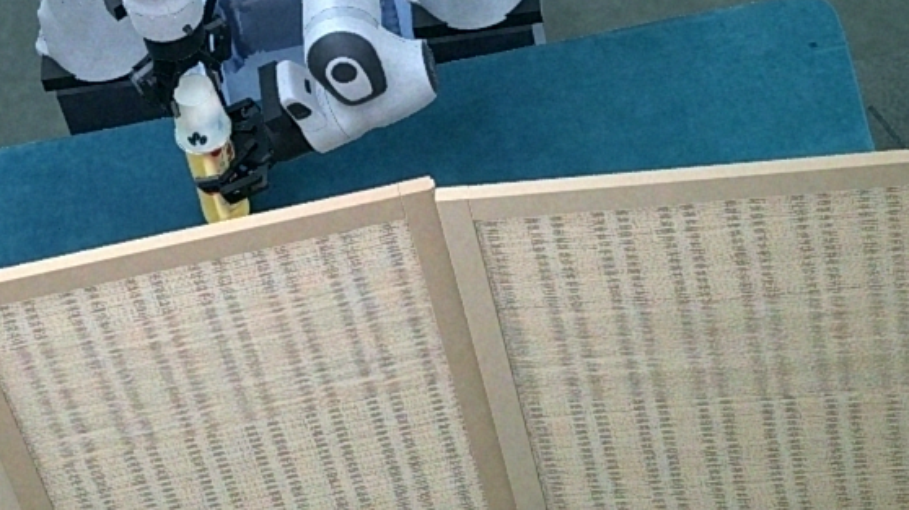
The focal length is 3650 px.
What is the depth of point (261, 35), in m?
4.936
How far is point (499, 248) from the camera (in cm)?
343.2
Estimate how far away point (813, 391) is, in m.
3.602
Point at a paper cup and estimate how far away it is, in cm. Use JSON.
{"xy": [202, 106], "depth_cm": 446.7}
